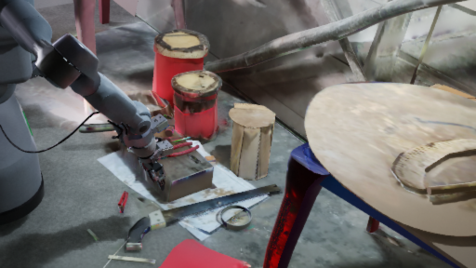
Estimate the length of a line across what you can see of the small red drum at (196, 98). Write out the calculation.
Actual size ≈ 27.7 cm
Edges: (196, 70), (196, 140)
Size in the image = 140 - 70 = 70 px
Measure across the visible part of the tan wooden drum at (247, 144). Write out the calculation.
Actual size ≈ 14.5 cm
Edges: (231, 143), (271, 146)
Size in the image = √((271 - 231)² + (146 - 143)²) = 40 px
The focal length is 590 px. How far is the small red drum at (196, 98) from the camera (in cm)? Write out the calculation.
Distance = focal length · actual size / size in the image = 590 · 27.7 / 70 = 233.5 cm
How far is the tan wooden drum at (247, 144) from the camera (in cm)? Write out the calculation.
Distance = focal length · actual size / size in the image = 590 · 14.5 / 40 = 213.9 cm
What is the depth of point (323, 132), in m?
1.40
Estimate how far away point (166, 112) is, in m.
2.43
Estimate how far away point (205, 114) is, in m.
2.29
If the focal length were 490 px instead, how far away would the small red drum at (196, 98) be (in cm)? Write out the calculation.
Distance = focal length · actual size / size in the image = 490 · 27.7 / 70 = 193.9 cm
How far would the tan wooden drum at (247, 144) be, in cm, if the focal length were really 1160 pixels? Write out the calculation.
Distance = focal length · actual size / size in the image = 1160 · 14.5 / 40 = 420.5 cm
